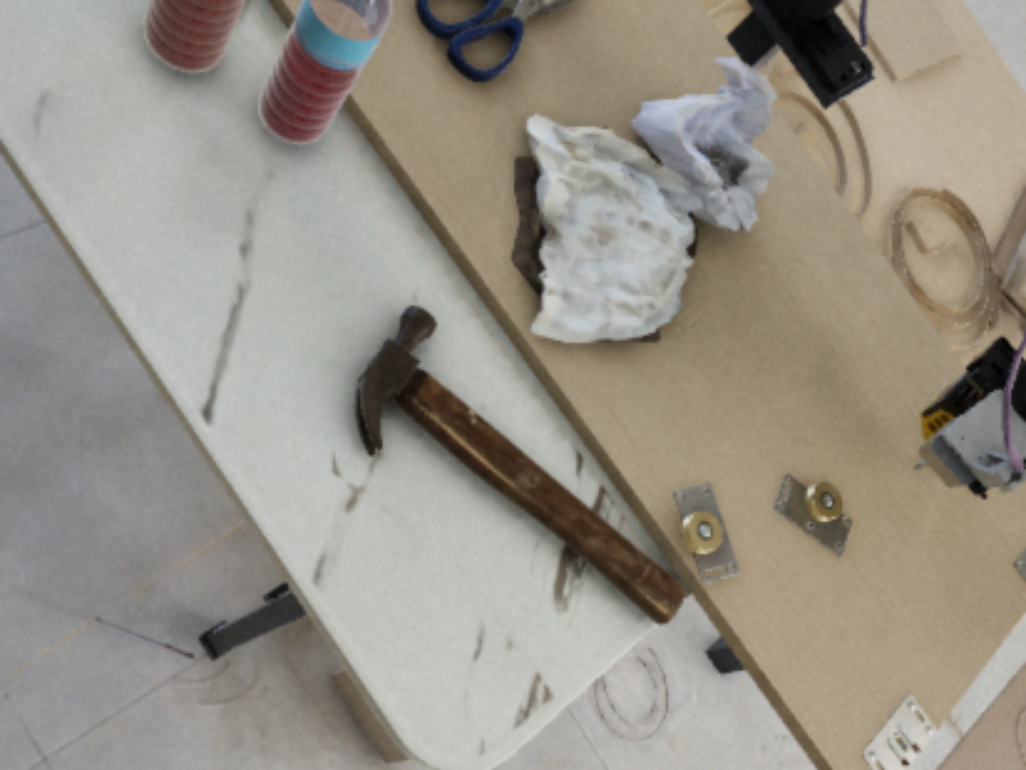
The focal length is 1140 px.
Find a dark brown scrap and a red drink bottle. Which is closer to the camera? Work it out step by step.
Dark brown scrap: at (530, 207), depth ≈ 89.2 cm
Red drink bottle: at (286, 98), depth ≈ 78.7 cm
Compare the depths: 78.7 < 89.2
Closer to the camera: red drink bottle
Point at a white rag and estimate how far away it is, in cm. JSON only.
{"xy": [607, 274], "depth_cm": 89.0}
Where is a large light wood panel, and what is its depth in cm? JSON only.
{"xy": [982, 140], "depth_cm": 242.2}
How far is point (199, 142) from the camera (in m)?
0.805
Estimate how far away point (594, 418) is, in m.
0.855
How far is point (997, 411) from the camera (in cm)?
86.3
